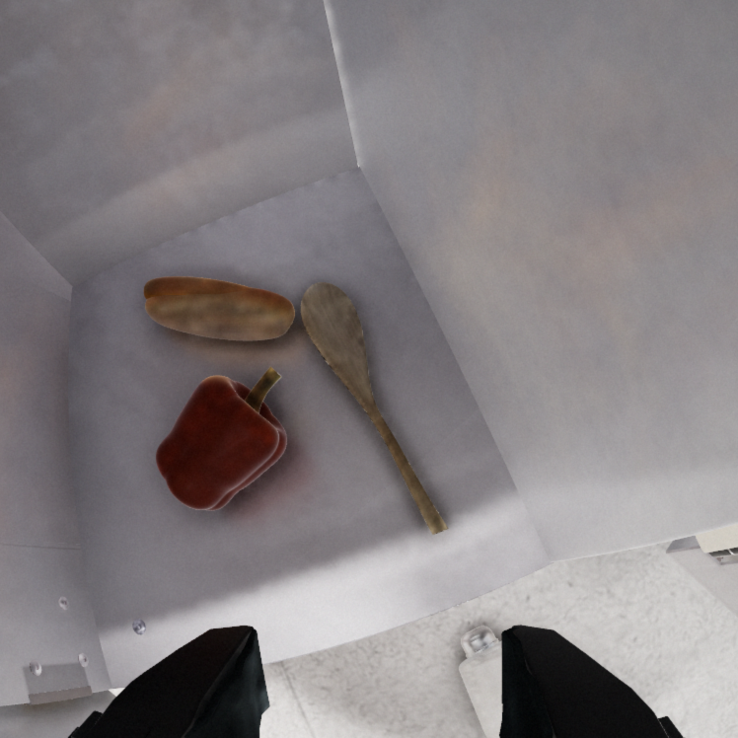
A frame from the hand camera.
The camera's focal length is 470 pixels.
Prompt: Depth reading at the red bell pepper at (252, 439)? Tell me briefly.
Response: Close to 18.7 centimetres.

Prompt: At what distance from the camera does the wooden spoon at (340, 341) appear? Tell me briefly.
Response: 24.7 centimetres from the camera.

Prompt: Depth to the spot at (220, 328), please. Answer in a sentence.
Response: It's roughly 24.4 centimetres from the lens.

